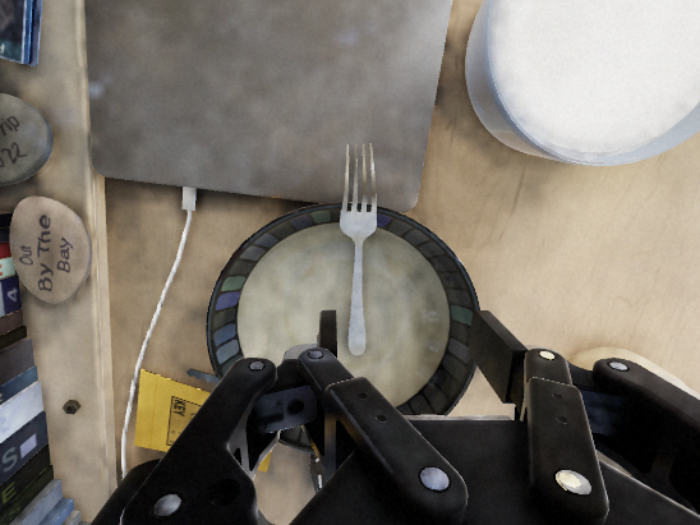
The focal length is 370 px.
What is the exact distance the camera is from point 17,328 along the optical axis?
301 mm

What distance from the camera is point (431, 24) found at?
26.2 cm

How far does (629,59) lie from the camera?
0.224 meters

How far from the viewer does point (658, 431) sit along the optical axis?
10.8 cm

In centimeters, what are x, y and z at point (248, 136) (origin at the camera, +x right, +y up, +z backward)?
(-7.6, 9.4, -27.5)

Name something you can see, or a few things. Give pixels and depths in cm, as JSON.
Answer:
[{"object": "deep water book", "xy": [30, 376], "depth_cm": 31.1}, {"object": "silver utensil", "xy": [357, 330], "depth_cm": 30.8}]

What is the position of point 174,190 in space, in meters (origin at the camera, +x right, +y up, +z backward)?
(-0.146, 0.059, -0.301)

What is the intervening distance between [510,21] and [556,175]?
0.132m

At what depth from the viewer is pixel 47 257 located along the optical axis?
0.929ft

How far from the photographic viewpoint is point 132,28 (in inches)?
10.15

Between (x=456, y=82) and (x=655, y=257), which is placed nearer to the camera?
(x=456, y=82)

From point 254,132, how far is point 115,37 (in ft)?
0.378

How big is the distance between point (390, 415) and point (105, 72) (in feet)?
1.022

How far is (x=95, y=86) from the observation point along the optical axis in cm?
26.5

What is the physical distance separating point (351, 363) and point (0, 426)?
11.49 inches

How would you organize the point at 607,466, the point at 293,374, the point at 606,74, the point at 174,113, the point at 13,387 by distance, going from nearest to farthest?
the point at 607,466, the point at 293,374, the point at 606,74, the point at 174,113, the point at 13,387

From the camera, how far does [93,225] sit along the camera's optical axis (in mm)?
291

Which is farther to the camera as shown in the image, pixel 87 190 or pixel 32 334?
pixel 32 334
